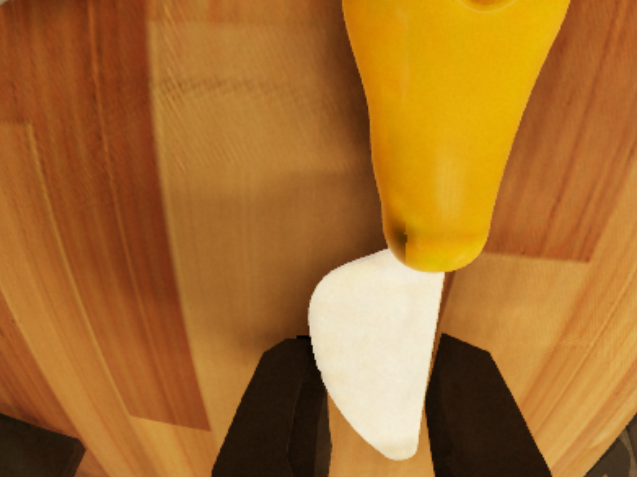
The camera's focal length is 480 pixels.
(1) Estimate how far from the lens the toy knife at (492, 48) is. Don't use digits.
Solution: forty-six millimetres
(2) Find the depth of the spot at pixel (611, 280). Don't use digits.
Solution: ninety-three millimetres
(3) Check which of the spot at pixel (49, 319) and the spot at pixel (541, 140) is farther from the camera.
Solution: the spot at pixel (49, 319)
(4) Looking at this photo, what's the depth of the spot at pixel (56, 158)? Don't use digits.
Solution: eighty-nine millimetres
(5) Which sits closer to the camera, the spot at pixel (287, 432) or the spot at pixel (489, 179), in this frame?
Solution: the spot at pixel (489, 179)
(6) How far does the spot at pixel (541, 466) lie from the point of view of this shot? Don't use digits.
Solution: sixty-seven millimetres
